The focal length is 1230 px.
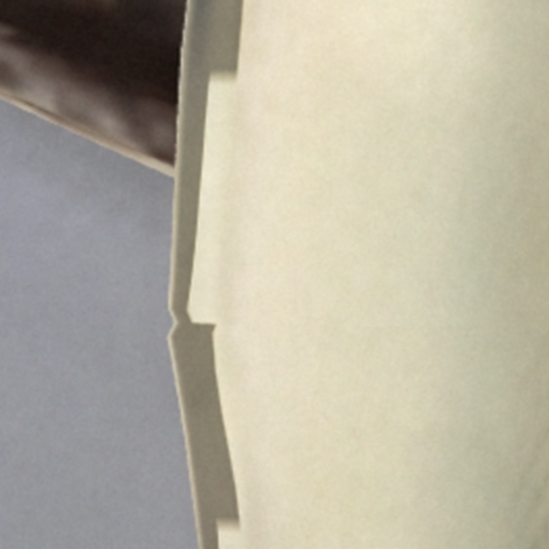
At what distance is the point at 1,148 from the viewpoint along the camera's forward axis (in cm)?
26.7

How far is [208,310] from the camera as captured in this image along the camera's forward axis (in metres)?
0.103

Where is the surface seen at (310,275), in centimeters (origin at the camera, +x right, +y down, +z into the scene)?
(0.3, 0.0, 10.0)

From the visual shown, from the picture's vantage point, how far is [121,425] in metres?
0.254

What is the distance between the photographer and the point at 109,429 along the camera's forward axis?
255mm

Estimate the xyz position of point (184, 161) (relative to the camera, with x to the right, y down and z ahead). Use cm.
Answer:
(-0.8, -1.0, 10.7)

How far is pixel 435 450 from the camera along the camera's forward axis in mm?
101

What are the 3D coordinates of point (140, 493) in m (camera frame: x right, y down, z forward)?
(-0.027, 0.044, 0.252)

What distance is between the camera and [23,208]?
0.264 m

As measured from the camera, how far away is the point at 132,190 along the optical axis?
0.838 ft

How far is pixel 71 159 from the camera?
261 millimetres

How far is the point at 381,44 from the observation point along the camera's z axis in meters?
0.098
